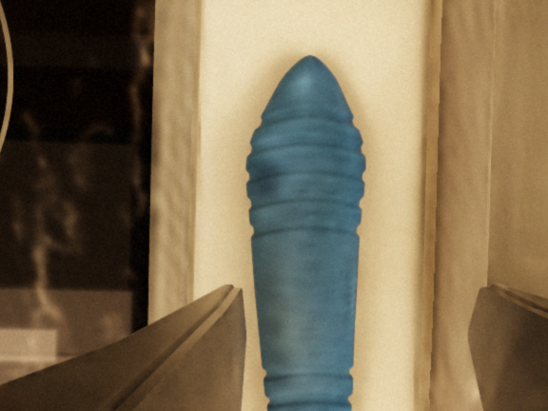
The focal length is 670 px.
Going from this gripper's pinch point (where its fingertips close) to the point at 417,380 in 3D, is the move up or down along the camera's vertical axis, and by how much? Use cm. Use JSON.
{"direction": "down", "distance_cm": 2.3}

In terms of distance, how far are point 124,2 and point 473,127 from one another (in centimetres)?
7.5

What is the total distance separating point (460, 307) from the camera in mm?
137

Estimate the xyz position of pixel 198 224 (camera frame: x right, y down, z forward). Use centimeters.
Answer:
(-1.6, 0.4, 14.1)

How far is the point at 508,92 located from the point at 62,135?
0.136 m

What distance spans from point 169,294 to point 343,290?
3.6cm

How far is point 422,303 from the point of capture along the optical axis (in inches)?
5.58

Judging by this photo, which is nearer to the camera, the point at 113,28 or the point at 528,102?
the point at 113,28

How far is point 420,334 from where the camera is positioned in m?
0.142

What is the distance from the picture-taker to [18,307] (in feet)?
0.452

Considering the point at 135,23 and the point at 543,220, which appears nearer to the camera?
the point at 135,23

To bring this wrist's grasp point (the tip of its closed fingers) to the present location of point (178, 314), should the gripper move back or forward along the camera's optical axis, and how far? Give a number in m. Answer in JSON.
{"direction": "back", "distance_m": 0.027}

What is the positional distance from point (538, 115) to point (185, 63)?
0.400ft

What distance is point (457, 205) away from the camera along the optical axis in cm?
13.6

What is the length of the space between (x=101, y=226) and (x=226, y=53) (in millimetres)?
44

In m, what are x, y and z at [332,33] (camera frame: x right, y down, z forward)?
(0.012, -0.036, 0.140)

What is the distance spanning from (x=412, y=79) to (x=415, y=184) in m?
0.022

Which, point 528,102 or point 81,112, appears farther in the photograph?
point 528,102

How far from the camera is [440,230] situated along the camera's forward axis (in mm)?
137

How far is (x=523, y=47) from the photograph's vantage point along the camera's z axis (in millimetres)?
205

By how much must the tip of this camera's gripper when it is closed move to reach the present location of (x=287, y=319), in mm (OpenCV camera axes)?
(-10, 7, 30)

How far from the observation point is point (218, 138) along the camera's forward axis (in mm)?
141

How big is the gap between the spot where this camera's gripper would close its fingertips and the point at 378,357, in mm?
51

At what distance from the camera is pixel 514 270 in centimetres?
20.7

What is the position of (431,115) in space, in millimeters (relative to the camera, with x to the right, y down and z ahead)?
(33, -19, 139)
